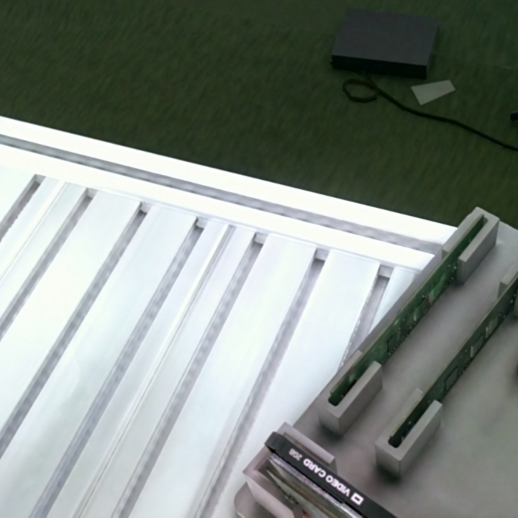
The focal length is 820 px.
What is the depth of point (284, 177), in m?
1.604
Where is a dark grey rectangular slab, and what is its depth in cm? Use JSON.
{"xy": [378, 39], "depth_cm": 173.9}
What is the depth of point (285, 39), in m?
1.825
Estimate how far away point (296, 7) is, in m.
1.883
